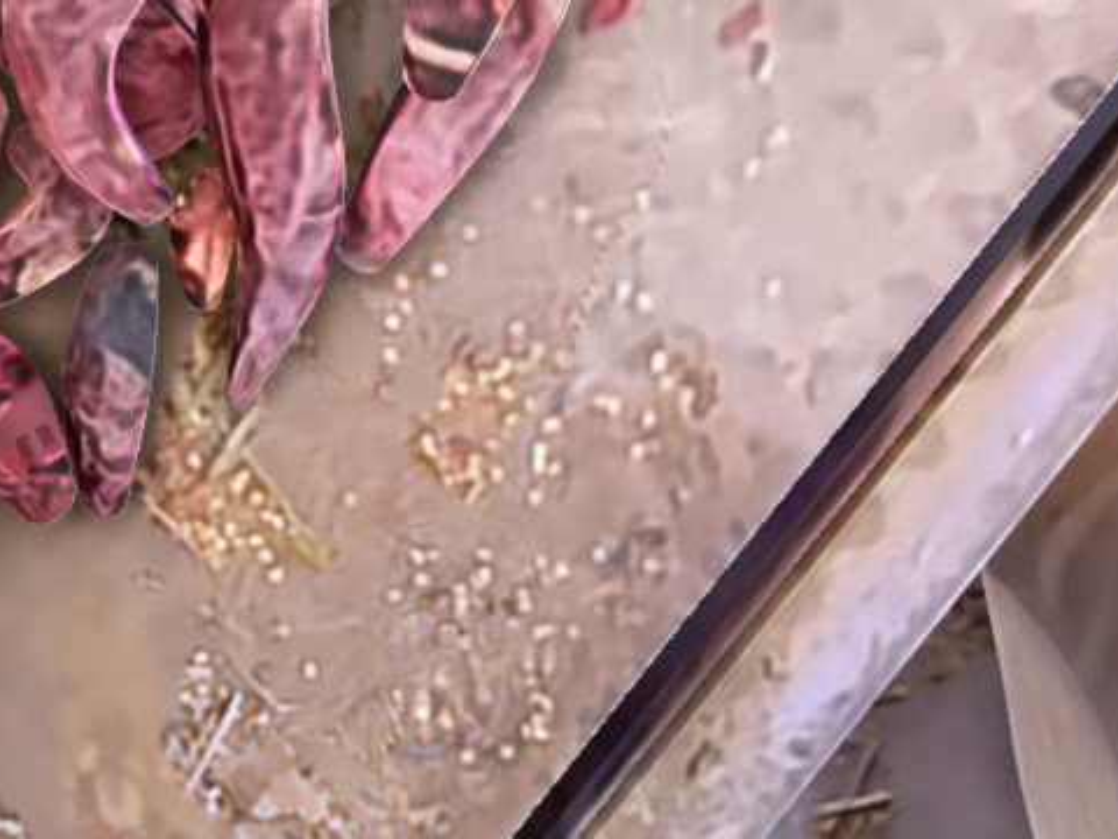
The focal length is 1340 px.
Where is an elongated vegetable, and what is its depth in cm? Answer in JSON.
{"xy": [119, 364], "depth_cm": 33.1}
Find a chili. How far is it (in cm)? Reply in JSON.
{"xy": [289, 173], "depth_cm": 31.6}
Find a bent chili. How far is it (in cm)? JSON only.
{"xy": [94, 140], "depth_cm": 31.2}
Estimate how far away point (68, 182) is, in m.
0.33
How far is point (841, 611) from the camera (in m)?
0.36
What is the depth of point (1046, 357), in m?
0.36
